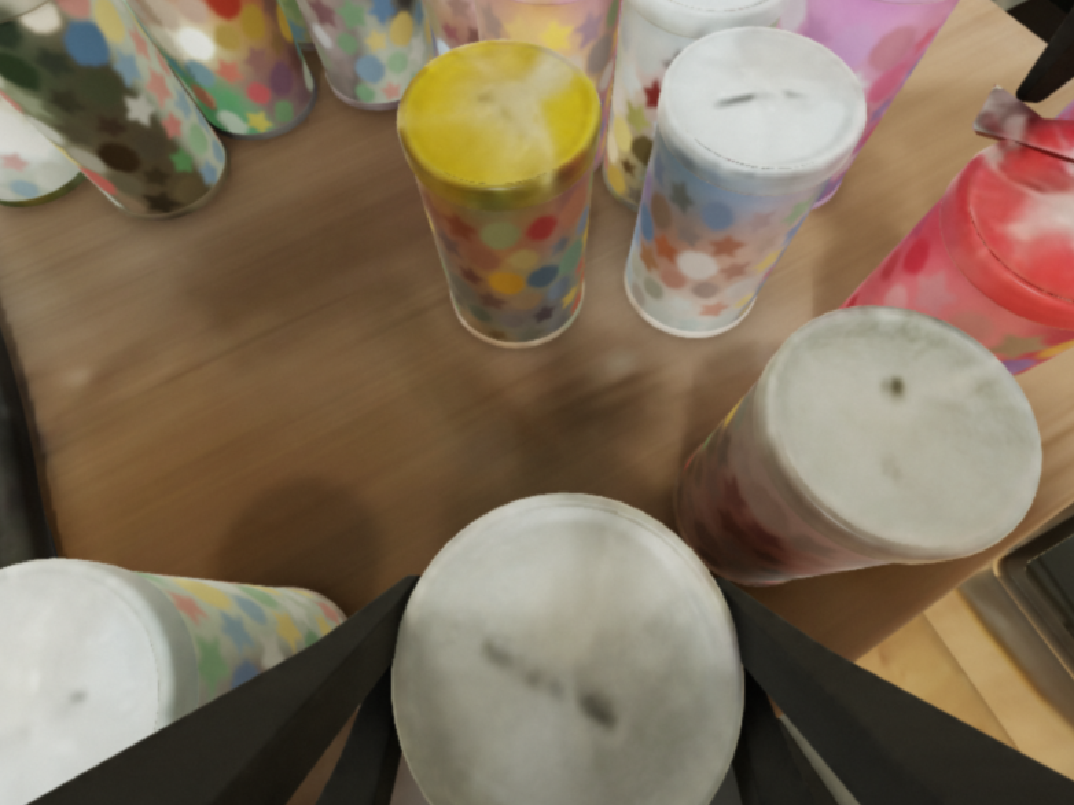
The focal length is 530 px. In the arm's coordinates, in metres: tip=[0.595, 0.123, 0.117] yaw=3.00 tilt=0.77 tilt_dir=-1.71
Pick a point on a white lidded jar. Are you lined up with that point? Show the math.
White lidded jar: at (92, 95)
Going straight down, the gripper lands at: (559, 606)
Offset right in the image ≈ -0.183 m
Offset up in the image ≈ 0.188 m
Image right, in the arm's axes = (cos(yaw), sin(yaw)) = (cos(3.00), sin(3.00)) = (-0.990, 0.141)
Image up, in the arm's axes = (-sin(yaw), cos(yaw)) = (-0.141, -0.990)
Move = offset right * image right + offset up * image up = -0.183 * (-0.990, 0.141) + 0.188 * (-0.141, -0.990) = (0.155, -0.212) m
Target = tip + move = (0.595, 0.123) + (0.155, -0.212) = (0.750, -0.089) m
Length of the move = sqrt(0.155^2 + (-0.212)^2) = 0.263 m
Lined up (within 0.02 m)? 0.263 >= 0.02, so no
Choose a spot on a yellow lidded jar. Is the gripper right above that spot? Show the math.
Yellow lidded jar: at (489, 254)
Going straight down, the gripper lands at: (559, 606)
Offset right in the image ≈ -0.025 m
Offset up in the image ≈ 0.113 m
Image right, in the arm's axes = (cos(yaw), sin(yaw)) = (cos(3.00), sin(3.00)) = (-0.990, 0.141)
Image up, in the arm's axes = (-sin(yaw), cos(yaw)) = (-0.141, -0.990)
Move = offset right * image right + offset up * image up = -0.025 * (-0.990, 0.141) + 0.113 * (-0.141, -0.990) = (0.009, -0.115) m
Target = tip + move = (0.595, 0.123) + (0.009, -0.115) = (0.604, 0.008) m
Length of the move = sqrt(0.009^2 + (-0.115)^2) = 0.115 m
Lined up (within 0.02 m)? 0.115 >= 0.02, so no
